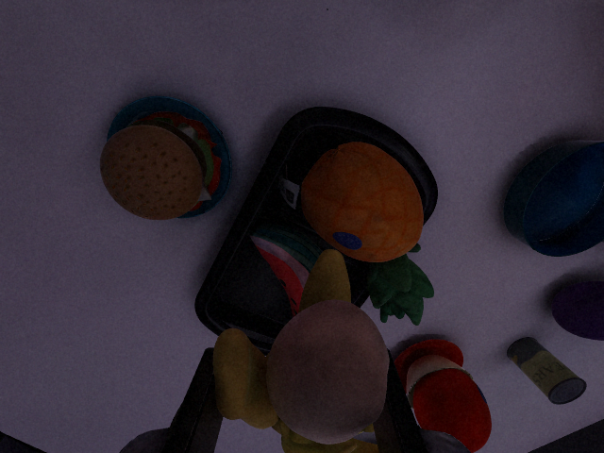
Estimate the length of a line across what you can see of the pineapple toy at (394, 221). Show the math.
Physical size: about 6.6 cm
Endpoints: (348, 256), (421, 202)
Size in the image = sqrt((421 - 348)^2 + (256 - 202)^2) = 91 px
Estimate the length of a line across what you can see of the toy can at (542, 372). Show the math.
Physical size: about 4.1 cm
Endpoints: (533, 382), (557, 358)
Size in the image = sqrt((557 - 533)^2 + (382 - 358)^2) = 34 px
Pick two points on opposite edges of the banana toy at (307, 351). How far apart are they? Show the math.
Physical size: about 5.3 cm
Endpoints: (213, 351), (387, 351)
Size in the image = 387 - 213 = 174 px
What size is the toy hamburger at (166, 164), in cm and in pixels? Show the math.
Physical size: about 8.2 cm
Endpoints: (106, 190), (216, 143)
Size in the image = sqrt((216 - 106)^2 + (190 - 143)^2) = 120 px
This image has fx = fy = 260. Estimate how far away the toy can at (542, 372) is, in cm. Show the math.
Distance = focal length * physical size / size in the image = 260 * 4.1 / 34 = 31.4 cm
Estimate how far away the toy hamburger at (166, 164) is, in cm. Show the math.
Distance = focal length * physical size / size in the image = 260 * 8.2 / 120 = 17.8 cm
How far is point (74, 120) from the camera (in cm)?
21.2
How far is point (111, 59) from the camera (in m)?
0.199
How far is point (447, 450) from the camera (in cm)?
6.6
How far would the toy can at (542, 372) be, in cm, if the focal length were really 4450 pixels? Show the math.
Distance = focal length * physical size / size in the image = 4450 * 4.1 / 34 = 536.6 cm
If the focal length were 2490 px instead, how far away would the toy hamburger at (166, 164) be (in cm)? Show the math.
Distance = focal length * physical size / size in the image = 2490 * 8.2 / 120 = 170.2 cm
